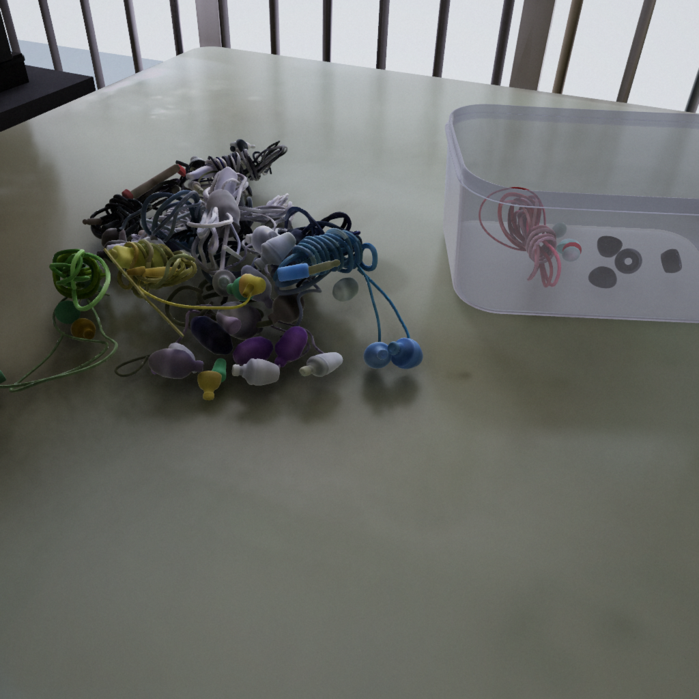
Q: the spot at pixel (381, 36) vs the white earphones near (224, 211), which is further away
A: I think the spot at pixel (381, 36).
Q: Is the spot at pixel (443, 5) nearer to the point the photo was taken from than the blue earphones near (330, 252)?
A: no
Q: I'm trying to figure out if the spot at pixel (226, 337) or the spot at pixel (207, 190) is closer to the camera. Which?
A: The nearer one is the spot at pixel (226, 337).
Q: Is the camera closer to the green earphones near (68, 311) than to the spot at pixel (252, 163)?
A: yes
